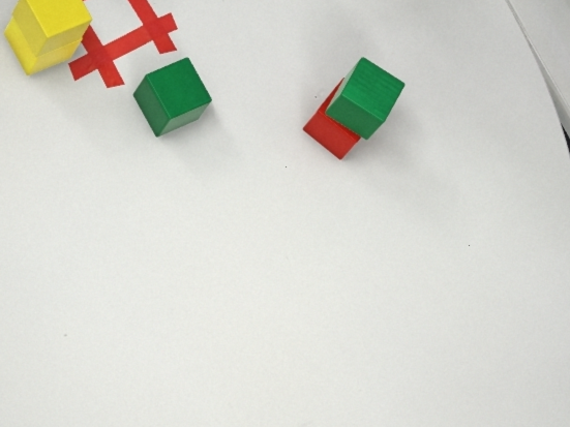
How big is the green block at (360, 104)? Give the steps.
Real size ≈ 6.8 cm
Opposite edges: (346, 128), (383, 69)
Size in the image = √((383 - 346)² + (128 - 69)²) = 70 px
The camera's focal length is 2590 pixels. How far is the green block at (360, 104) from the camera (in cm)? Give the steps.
Depth = focal length × real size / size in the image = 2590 × 6.8 / 70 = 251.6 cm
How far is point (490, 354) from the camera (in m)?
2.523
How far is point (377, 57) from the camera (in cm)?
259.6
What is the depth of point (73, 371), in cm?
237.4
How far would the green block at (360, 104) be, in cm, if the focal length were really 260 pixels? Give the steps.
Depth = focal length × real size / size in the image = 260 × 6.8 / 70 = 25.3 cm
